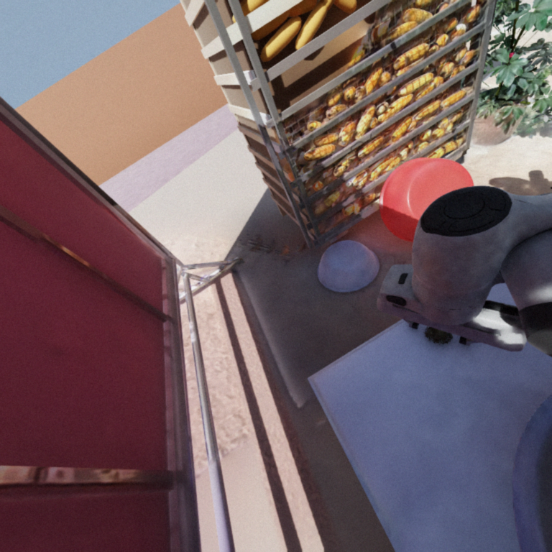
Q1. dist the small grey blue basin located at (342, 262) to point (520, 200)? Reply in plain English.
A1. Measured in 3D, the distance from the small grey blue basin located at (342, 262) to point (520, 200) is 1037 mm.

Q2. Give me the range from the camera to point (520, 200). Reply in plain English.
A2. Point (520, 200) appears at a camera distance of 219 mm.

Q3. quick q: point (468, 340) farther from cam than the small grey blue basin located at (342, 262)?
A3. No

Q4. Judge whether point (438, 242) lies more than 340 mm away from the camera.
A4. No

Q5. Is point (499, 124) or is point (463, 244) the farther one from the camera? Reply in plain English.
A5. Of the pair point (499, 124) and point (463, 244), the one farther out is point (499, 124).

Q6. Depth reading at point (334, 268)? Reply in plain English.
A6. From where the picture was taken, point (334, 268) is about 1245 mm away.

